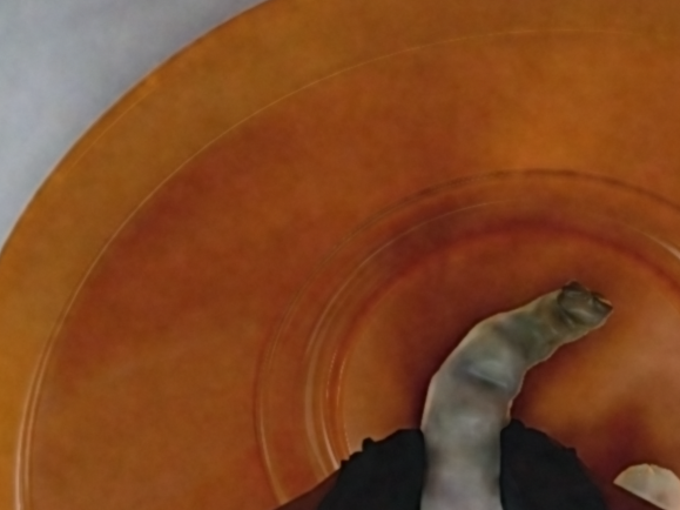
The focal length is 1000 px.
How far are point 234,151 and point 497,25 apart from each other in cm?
3.7

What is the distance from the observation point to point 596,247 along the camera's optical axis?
0.17 meters

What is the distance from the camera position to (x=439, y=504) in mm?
167

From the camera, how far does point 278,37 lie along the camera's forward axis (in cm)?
12.0

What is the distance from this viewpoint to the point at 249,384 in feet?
0.57

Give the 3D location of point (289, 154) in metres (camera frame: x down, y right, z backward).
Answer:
(-0.014, -0.007, -0.137)

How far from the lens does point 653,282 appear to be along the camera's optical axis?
0.547 feet

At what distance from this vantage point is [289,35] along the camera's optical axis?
120mm

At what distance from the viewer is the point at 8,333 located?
139 mm

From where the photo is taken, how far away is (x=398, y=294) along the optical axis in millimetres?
172

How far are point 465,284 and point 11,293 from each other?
73 millimetres

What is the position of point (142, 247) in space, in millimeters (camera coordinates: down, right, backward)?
(-1, -26, -138)

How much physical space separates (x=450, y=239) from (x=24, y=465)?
7.4 cm

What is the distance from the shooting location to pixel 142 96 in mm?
125

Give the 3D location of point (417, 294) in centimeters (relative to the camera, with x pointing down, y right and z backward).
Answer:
(0.7, 1.4, -17.2)
